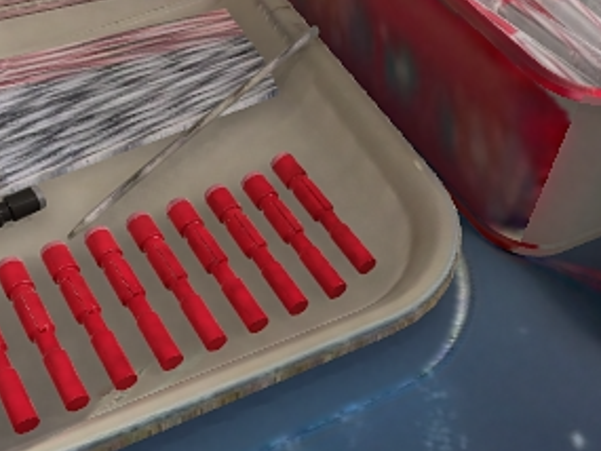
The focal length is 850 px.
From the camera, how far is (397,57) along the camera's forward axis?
27.5 cm

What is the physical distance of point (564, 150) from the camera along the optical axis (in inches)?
9.04

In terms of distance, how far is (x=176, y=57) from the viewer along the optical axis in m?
0.299

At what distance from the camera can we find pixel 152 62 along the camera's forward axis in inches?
11.65

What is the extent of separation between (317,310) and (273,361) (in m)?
0.033

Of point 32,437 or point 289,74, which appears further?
point 289,74

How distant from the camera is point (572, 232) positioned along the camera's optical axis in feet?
0.842

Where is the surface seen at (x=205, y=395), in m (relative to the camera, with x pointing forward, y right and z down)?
(0.194, -0.022, 0.039)

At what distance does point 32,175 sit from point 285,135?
81mm

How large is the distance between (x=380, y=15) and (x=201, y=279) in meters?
0.106

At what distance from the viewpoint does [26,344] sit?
0.705 ft

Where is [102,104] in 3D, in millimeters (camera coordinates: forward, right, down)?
(278, -65, -39)

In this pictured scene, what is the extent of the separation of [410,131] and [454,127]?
0.024 metres

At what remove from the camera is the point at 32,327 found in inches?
8.30

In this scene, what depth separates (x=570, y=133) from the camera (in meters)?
0.226
